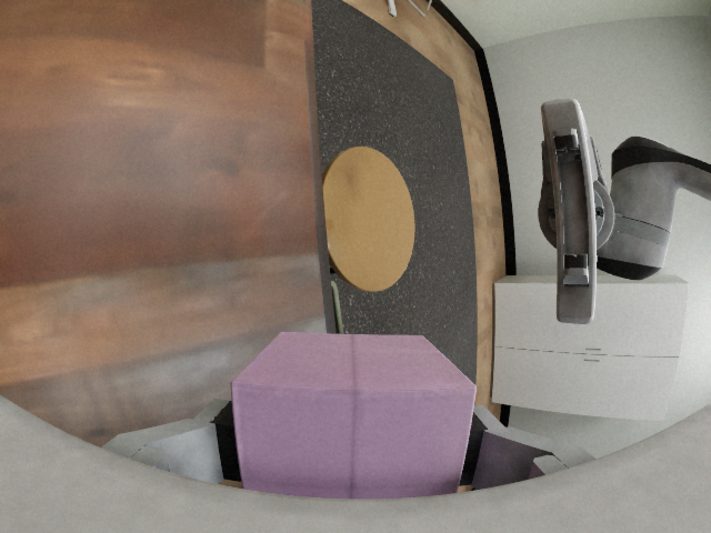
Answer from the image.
For the spot at pixel (351, 241) and the spot at pixel (434, 210), whose distance to the camera is larger? The spot at pixel (434, 210).
From this vantage point, how far off is the spot at pixel (562, 132)? ~17.6 cm.
Can you tell how far the spot at pixel (479, 470) is from the camera? ~6.4 cm.
What's the camera depth reading for the spot at pixel (281, 515)? ~2.8 cm.
If you measured from the camera, how much farther would the spot at pixel (279, 308) be than the spot at pixel (117, 251)? ~8.4 cm.
